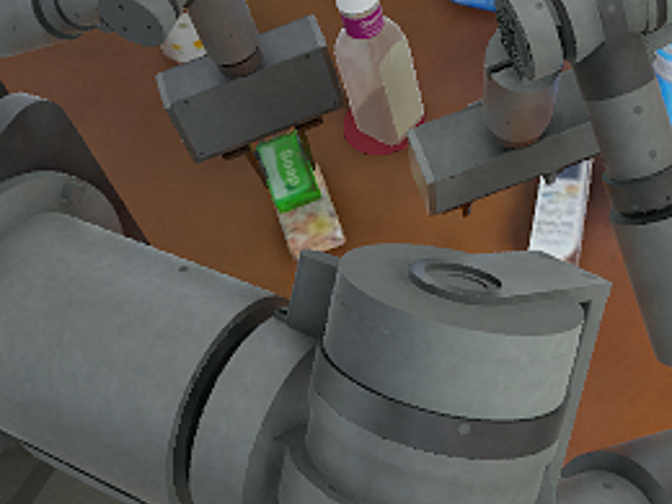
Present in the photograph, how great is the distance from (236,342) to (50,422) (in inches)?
3.39

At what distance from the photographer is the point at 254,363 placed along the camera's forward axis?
42.7 cm

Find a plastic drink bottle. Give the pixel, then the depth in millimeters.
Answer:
[388,81], 1084 millimeters

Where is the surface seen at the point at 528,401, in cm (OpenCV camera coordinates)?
(6.7, 5.2, 38.1)

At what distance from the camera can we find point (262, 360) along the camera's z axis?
42.7 cm

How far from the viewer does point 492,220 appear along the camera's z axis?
1.08 meters

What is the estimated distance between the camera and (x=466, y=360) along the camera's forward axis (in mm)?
368

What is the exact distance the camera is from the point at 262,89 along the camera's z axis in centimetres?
96.3

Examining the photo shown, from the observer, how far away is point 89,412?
44.3 cm

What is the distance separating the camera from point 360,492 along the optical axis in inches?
15.44

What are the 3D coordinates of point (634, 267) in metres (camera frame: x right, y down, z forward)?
(0.185, 0.010, 0.679)

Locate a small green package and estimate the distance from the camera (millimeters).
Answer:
[283, 156], 1090 millimeters

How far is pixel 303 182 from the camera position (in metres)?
1.07

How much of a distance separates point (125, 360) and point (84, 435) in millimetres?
38
